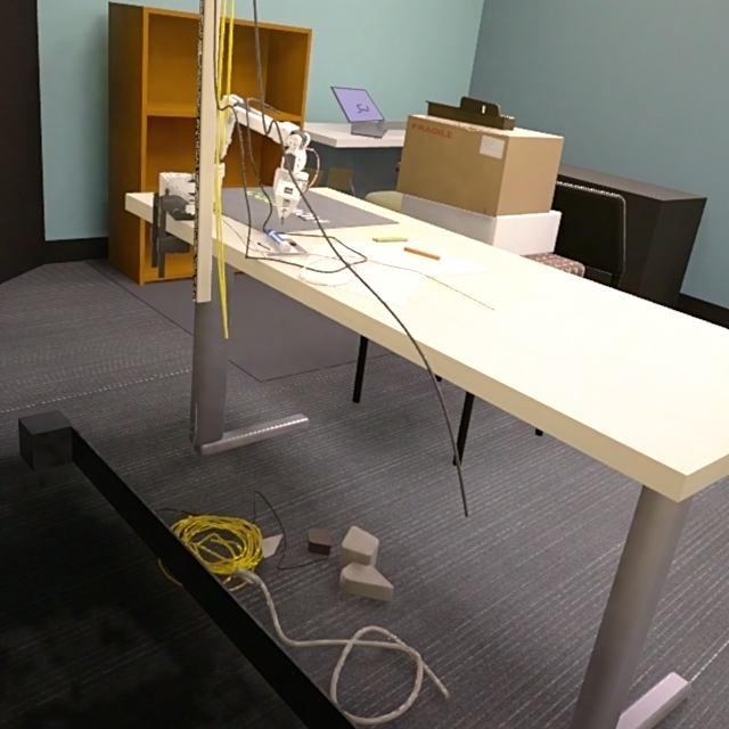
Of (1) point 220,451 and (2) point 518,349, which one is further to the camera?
(1) point 220,451

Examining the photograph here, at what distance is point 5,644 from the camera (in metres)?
1.478

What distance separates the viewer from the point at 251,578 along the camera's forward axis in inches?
61.32

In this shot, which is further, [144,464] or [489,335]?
[144,464]

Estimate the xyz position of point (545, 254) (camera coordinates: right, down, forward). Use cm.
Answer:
(55.2, -33.6, 239.4)

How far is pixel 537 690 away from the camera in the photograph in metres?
1.537

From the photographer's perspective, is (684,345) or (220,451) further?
(220,451)

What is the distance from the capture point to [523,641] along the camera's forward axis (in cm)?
166.1

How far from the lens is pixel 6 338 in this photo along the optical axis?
276.2 centimetres

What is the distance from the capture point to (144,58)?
3094 mm

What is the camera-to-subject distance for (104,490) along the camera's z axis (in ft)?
6.355

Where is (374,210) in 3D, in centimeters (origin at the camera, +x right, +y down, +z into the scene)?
(2.5, -39.8, 201.8)

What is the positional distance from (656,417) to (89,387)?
1.938m

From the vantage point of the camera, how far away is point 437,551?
1918 millimetres

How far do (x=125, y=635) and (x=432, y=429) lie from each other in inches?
48.93

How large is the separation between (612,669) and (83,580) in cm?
108.1

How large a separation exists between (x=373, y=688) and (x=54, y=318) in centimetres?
208.2

